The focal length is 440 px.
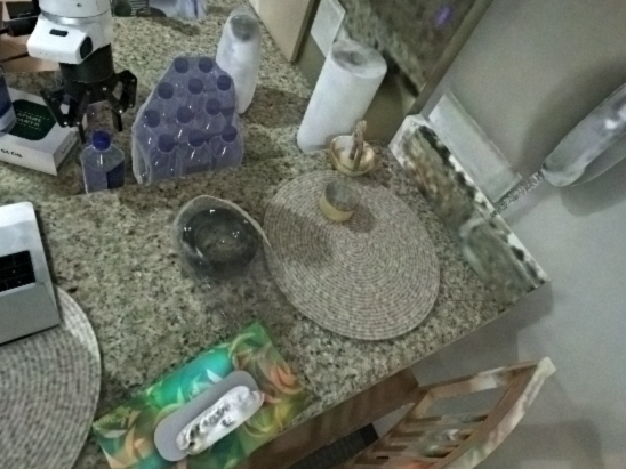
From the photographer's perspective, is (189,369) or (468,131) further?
(468,131)

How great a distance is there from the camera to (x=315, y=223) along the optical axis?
0.861 m

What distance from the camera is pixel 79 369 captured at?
24.30 inches

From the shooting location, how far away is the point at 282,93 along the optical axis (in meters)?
1.222

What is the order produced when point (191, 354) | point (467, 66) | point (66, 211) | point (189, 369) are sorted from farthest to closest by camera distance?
point (467, 66) → point (66, 211) → point (191, 354) → point (189, 369)

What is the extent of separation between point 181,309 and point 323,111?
0.549 m

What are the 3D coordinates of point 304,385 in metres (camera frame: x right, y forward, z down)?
(-0.014, 0.703, 0.224)

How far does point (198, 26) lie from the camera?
1.268 meters

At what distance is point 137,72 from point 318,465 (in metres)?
1.366

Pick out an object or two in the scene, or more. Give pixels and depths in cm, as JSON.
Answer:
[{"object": "round placemat", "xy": [376, 245], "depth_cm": 87.6}, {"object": "wooden chair", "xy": [314, 435], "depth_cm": 96.8}]

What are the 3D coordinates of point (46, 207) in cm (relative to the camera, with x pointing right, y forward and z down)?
(-44.0, 72.2, -5.1)

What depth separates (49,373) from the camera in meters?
0.604

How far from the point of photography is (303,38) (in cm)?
124.8

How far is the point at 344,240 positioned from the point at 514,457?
65.2 centimetres

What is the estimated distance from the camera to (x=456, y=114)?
2.957ft

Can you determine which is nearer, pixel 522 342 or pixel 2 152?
pixel 2 152

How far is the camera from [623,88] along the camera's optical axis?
588 mm

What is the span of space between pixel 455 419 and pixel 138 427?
535 millimetres
